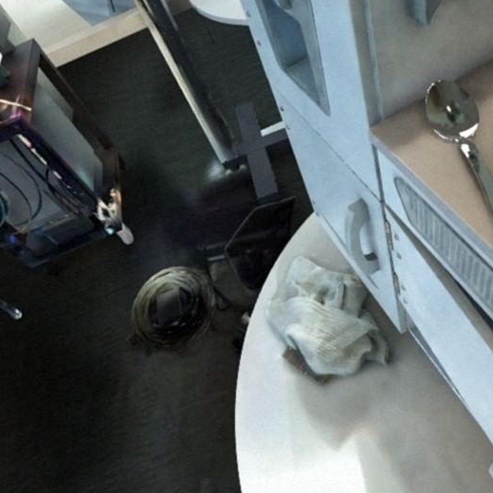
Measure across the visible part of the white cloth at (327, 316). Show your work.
Actual span ≈ 15.0 cm
Opposite edges: (278, 336), (363, 302)
Apparent span = √((363 − 278)² + (336 − 302)²) = 92 px
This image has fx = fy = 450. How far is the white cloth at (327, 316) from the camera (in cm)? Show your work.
Depth = focal length × actual span ÷ apparent span = 450 × 15.0 ÷ 92 = 73.4 cm
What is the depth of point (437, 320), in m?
0.409
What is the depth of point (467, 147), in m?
0.283
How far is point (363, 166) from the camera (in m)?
0.393
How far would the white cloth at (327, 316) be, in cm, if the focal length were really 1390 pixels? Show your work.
Depth = focal length × actual span ÷ apparent span = 1390 × 15.0 ÷ 92 = 226.6 cm
